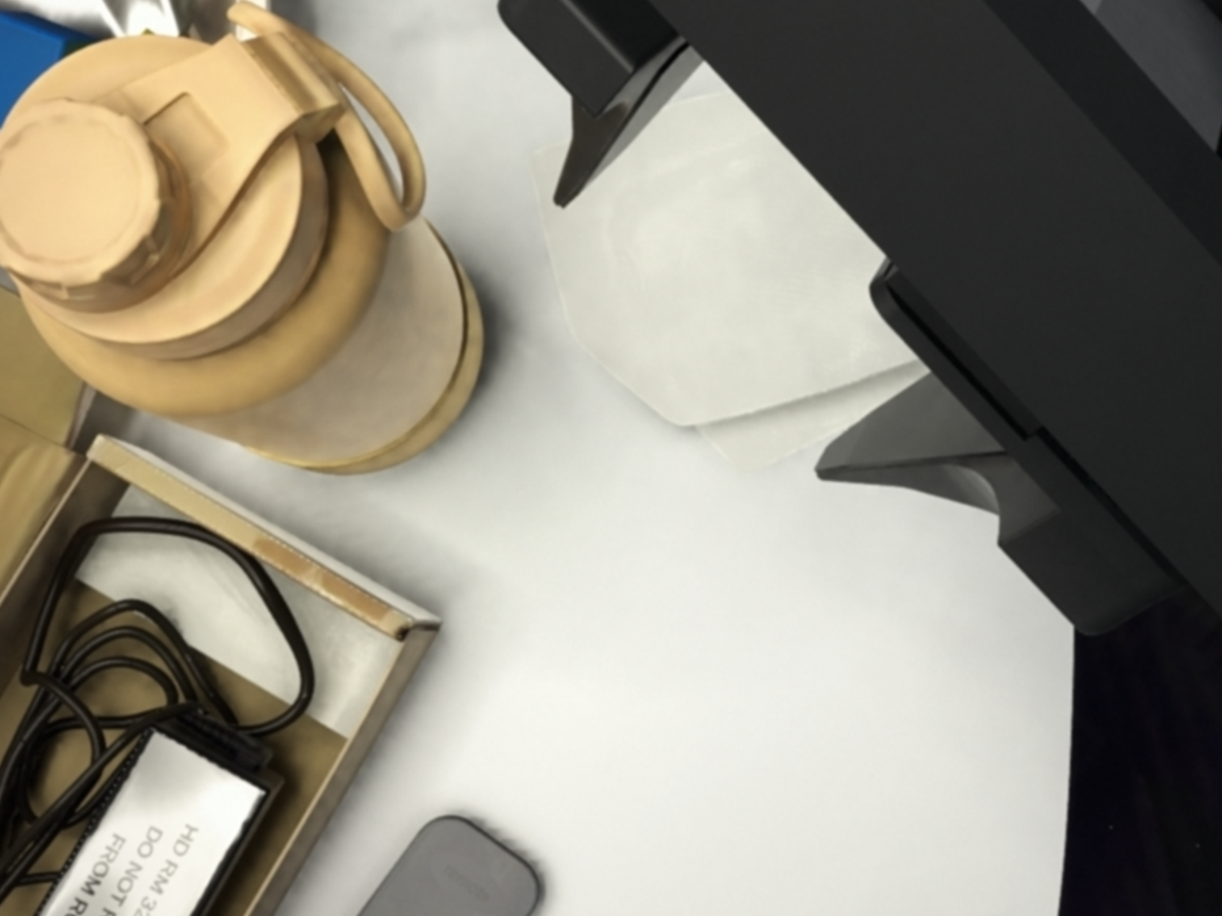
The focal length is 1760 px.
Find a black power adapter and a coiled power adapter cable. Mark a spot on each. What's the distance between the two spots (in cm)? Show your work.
Black power adapter: at (172, 877), depth ~ 55.0 cm
Coiled power adapter cable: at (32, 720), depth ~ 57.4 cm
Difference in the image plane ~ 7.0 cm
Depth difference = 57.4 - 55.0 = 2.4 cm
Straight-line distance = sqrt(difference in the image plane**2 + depth difference**2) = sqrt(7.0**2 + 2.4**2) = 7.4 cm
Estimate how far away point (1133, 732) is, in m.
1.374
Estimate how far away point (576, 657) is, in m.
0.605
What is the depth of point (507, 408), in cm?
61.3
